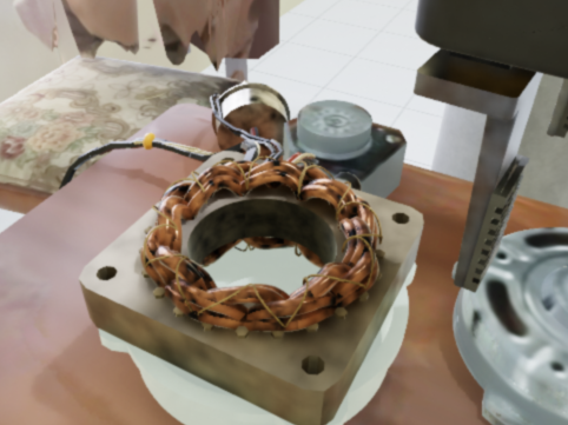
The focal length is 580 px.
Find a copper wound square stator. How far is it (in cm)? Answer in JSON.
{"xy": [337, 318], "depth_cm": 18.5}
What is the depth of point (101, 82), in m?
0.97
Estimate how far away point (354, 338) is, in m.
0.18
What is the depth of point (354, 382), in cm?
19.0
